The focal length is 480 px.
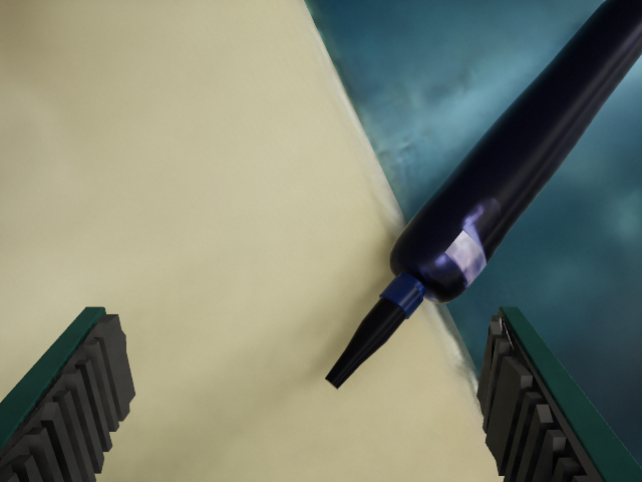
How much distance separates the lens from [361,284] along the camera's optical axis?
22.2cm

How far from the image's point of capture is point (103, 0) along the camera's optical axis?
0.191 metres

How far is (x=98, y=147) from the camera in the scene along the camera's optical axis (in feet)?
0.617

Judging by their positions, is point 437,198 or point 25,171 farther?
point 437,198

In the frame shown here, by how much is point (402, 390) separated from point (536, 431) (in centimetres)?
15.5

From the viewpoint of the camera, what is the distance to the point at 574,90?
0.741ft

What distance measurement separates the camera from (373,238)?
8.86 inches

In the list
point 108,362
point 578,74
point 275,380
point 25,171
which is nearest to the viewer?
point 108,362

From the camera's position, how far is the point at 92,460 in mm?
93

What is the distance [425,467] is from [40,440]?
0.198 m

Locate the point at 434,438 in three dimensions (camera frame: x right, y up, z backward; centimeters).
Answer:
(5.5, -9.6, -23.2)

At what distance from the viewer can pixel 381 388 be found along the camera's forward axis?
0.224 metres

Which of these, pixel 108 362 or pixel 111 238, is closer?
pixel 108 362

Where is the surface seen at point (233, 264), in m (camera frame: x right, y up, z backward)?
(-0.037, -0.010, -0.203)

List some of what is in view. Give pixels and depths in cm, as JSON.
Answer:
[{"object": "black power screwdriver", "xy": [470, 208], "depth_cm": 20.3}]

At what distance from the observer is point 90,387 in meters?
0.090

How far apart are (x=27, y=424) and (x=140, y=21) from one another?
0.560 feet

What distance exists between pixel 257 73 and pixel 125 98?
0.056 meters
